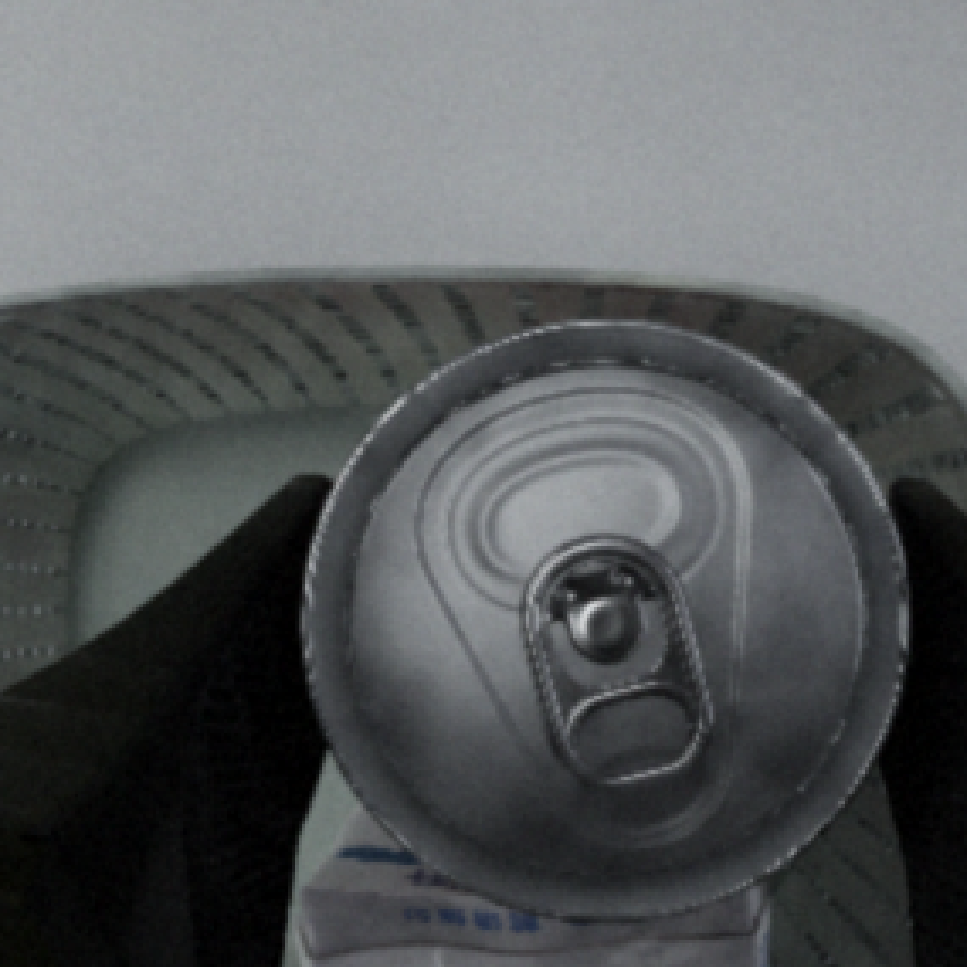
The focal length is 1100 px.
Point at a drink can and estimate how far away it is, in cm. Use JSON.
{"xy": [683, 592], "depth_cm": 9.4}
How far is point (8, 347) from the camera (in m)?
0.19
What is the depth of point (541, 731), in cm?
9.5
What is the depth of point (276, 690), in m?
0.10
